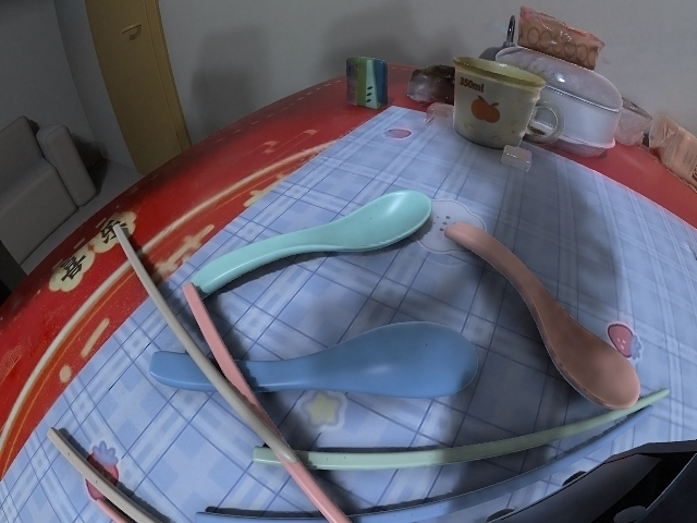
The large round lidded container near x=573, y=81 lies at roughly 0.230 metres from the camera.
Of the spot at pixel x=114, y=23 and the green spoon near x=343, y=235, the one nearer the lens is the green spoon near x=343, y=235.
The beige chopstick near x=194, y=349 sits 0.118 metres from the camera.
